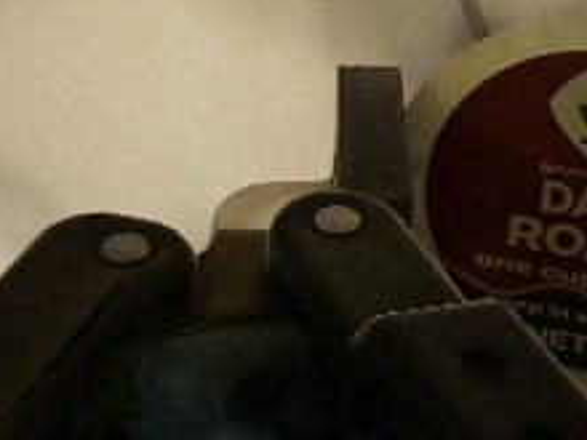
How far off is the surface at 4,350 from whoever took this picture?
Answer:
106 mm from the camera.
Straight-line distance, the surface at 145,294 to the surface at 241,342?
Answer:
They're about 11 mm apart.
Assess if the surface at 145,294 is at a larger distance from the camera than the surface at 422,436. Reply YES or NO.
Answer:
YES
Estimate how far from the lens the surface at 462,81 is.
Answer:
It's roughly 166 mm from the lens.
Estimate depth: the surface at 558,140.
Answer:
162 mm, roughly.
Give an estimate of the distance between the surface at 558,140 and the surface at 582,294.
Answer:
That's roughly 19 mm.
